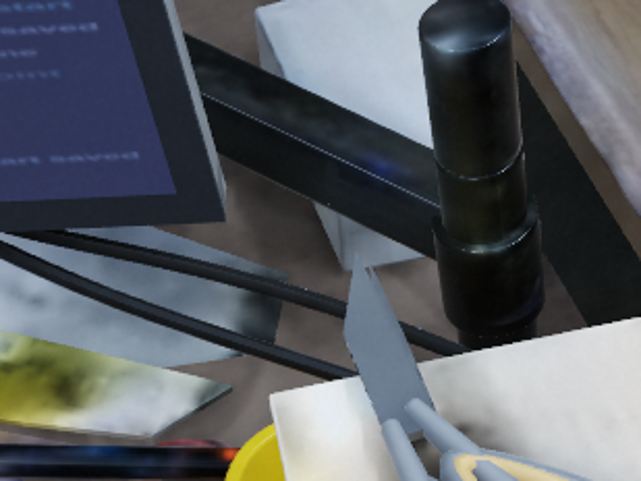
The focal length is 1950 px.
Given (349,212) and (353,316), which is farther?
(349,212)

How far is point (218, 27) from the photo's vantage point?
1.08 meters

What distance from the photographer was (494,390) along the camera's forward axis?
66.9 centimetres

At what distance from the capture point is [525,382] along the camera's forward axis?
671mm

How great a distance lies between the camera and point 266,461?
0.82m

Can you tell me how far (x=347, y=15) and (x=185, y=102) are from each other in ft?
0.81

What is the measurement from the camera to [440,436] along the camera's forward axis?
0.64 m

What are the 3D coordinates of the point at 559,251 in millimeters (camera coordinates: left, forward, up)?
(-212, 1731, -10)

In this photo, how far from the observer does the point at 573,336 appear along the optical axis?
0.68 metres

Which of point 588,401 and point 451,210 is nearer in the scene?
point 588,401

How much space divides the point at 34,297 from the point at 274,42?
0.571ft

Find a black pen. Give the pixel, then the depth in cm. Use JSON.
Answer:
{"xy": [164, 457], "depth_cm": 85.0}

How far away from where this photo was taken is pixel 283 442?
661mm

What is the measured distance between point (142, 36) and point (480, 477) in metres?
0.22

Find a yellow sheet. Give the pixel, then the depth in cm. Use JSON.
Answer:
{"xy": [150, 405], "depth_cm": 90.0}

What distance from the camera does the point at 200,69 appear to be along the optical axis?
87.6 centimetres

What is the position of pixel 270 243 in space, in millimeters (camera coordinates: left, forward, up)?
(25, 971, -2)

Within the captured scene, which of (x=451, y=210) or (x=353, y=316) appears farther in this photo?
(x=451, y=210)

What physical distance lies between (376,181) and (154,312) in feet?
0.36
